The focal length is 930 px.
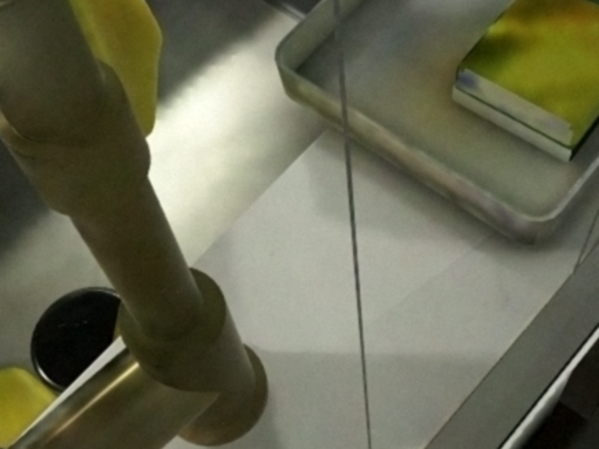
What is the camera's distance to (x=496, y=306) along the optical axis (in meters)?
0.434

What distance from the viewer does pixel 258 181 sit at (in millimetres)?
761

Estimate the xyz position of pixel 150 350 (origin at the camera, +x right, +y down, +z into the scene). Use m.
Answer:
(-0.055, 0.046, 0.340)

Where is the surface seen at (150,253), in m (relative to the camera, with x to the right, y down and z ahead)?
(-0.046, 0.009, 0.286)

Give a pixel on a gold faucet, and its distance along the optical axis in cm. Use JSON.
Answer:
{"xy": [164, 368], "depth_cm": 34.2}

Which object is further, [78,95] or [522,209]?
[522,209]

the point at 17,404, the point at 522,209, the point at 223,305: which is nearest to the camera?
the point at 223,305

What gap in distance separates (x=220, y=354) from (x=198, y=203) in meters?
0.412

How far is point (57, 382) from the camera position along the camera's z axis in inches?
27.21

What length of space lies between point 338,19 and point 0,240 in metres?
0.681

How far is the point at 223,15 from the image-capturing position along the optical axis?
850 mm

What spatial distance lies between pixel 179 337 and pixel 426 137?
0.646ft

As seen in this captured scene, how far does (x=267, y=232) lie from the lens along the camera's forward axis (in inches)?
18.30

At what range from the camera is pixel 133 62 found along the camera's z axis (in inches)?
16.06

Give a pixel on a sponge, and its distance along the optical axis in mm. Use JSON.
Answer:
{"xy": [557, 85], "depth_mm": 452}

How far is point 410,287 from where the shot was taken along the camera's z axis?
443mm

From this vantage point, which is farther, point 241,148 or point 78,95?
point 241,148

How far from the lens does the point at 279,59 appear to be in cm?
48.2

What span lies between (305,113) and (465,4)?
0.940ft
